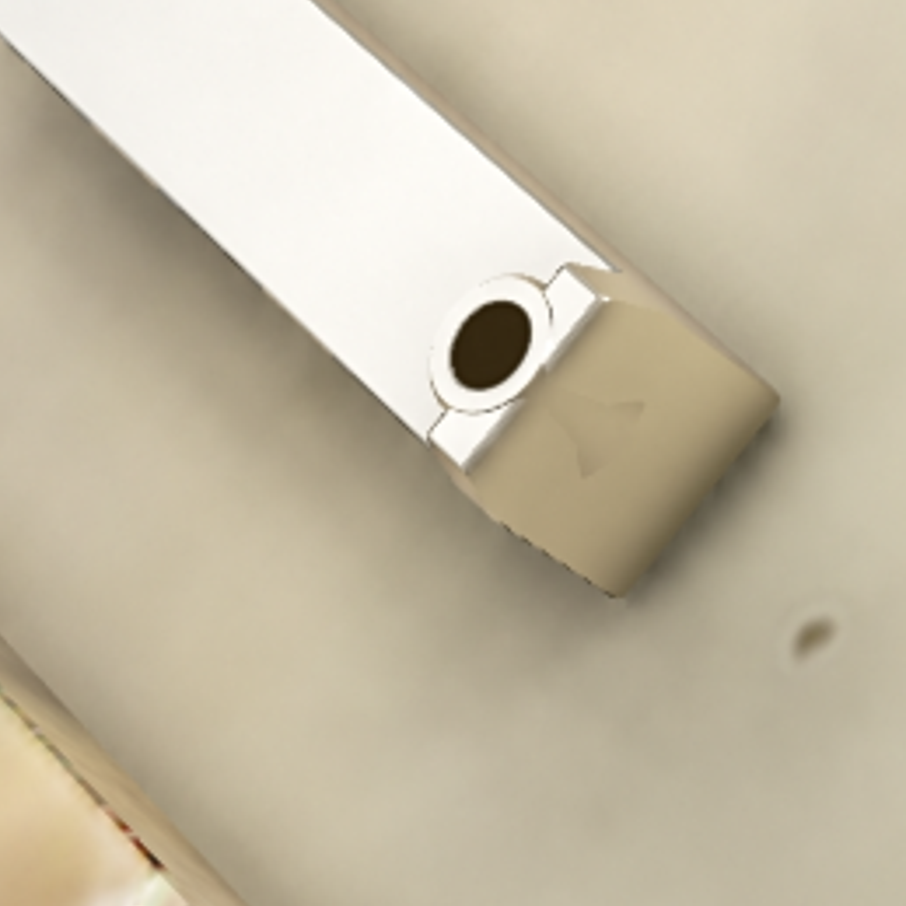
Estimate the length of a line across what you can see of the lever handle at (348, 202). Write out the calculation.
Actual size ≈ 2.9 cm
Opposite edges: (268, 293), (443, 95)
Size in pixels = √((443 - 268)² + (293 - 95)²) = 264 px
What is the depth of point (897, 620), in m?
0.629
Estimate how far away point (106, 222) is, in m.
0.714
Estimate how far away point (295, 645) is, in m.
0.670
